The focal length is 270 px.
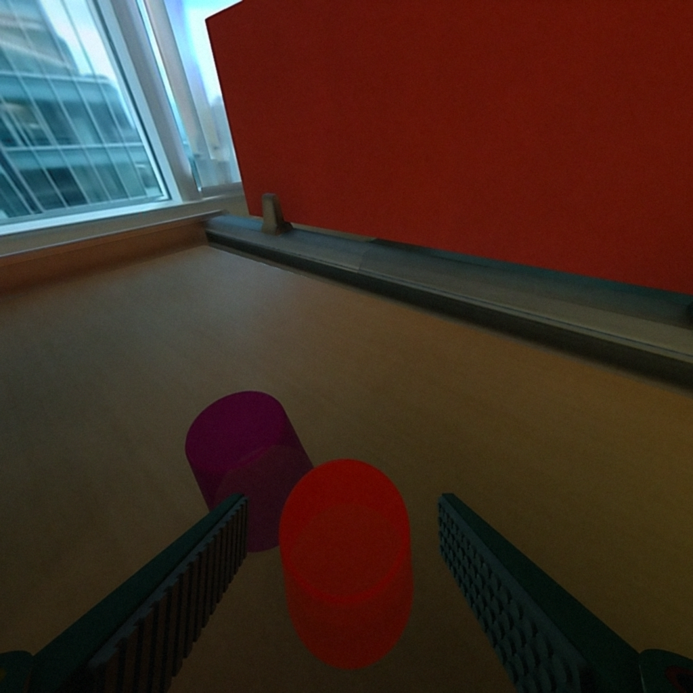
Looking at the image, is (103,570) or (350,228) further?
(350,228)

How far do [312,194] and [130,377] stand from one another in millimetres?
419

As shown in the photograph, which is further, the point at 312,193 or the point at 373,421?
the point at 312,193

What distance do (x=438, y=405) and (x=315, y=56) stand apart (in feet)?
1.636

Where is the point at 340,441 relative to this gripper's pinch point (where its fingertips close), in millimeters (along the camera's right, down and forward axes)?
(-4, 11, 120)

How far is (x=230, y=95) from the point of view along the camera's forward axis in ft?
1.646

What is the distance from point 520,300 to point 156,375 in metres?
0.461

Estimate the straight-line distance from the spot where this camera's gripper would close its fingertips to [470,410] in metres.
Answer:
0.186

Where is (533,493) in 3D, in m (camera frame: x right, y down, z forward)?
(0.138, 0.108, 0.197)

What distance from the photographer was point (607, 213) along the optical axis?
0.925 feet

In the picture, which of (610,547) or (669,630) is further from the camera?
(610,547)

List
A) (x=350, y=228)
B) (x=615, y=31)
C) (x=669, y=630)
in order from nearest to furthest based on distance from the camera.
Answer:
1. (x=669, y=630)
2. (x=615, y=31)
3. (x=350, y=228)

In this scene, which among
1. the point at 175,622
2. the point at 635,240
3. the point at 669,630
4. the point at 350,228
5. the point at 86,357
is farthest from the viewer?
the point at 350,228

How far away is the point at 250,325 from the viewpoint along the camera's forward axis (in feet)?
1.289

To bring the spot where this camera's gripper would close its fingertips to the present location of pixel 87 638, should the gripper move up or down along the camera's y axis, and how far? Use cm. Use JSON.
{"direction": "up", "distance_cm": 2.2}

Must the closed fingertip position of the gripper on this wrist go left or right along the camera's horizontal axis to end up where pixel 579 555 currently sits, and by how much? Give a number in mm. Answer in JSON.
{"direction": "right", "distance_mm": 147}

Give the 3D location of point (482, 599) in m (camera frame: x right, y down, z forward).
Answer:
(0.037, 0.068, 0.072)

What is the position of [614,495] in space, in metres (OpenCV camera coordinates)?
(0.194, 0.108, 0.194)

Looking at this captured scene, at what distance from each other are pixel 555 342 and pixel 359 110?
41.2 centimetres

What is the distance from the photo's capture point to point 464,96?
0.303 meters

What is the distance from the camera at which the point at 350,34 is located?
339 mm

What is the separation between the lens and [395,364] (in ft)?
1.031

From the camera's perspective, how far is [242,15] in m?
0.411

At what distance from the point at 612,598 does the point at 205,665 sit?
22.5cm

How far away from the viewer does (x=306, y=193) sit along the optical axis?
510 millimetres

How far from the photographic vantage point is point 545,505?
7.49 inches

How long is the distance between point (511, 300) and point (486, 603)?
361 mm
